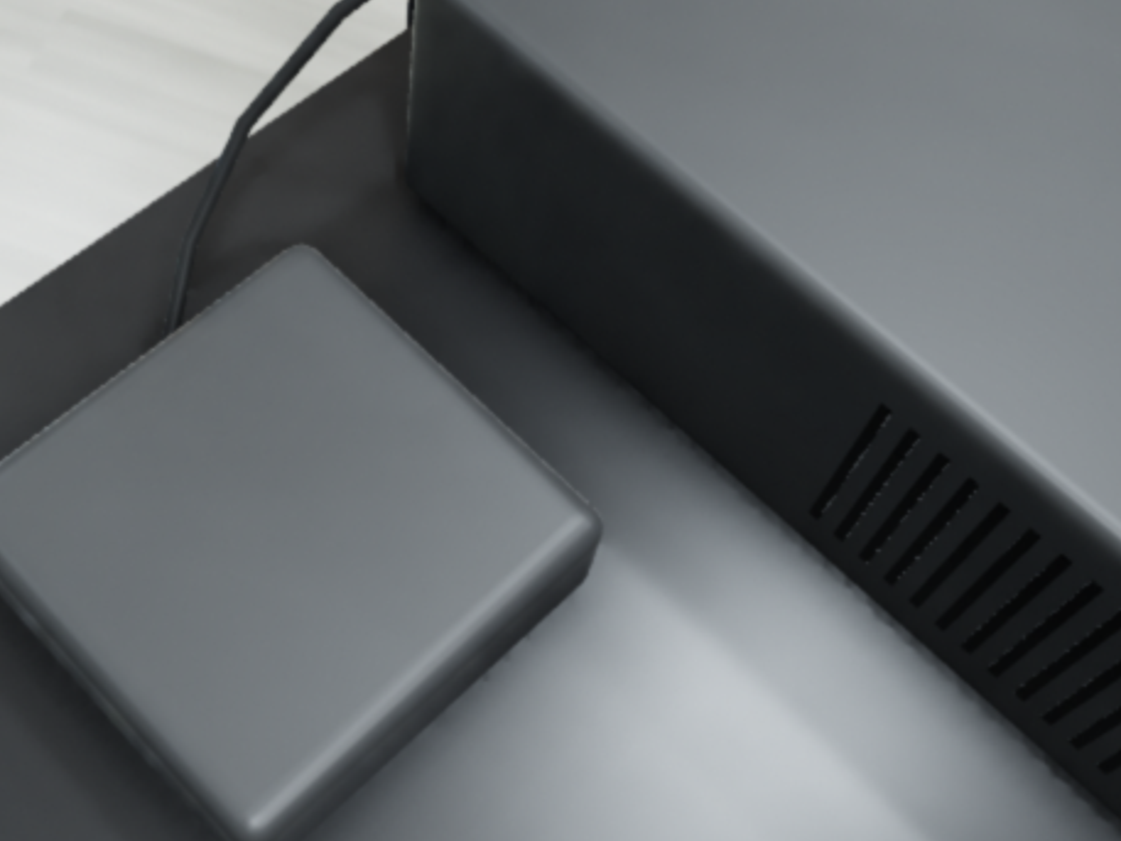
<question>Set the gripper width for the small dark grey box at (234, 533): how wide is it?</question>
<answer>114 millimetres</answer>
